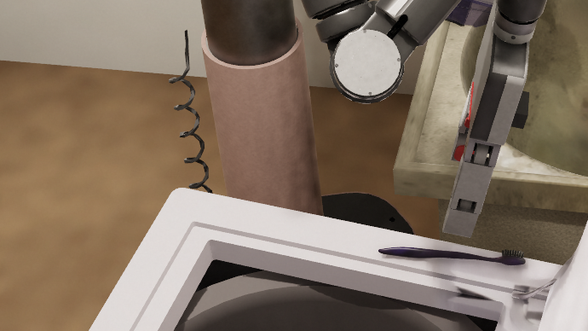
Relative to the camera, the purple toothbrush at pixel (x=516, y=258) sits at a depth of 1.98 m.
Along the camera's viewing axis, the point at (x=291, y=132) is 2.45 m out.
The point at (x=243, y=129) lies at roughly 2.43 m from the camera.
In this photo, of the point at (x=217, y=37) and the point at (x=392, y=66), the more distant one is the point at (x=217, y=37).
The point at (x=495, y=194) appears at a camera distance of 2.17 m.
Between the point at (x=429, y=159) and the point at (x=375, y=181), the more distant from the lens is the point at (x=375, y=181).
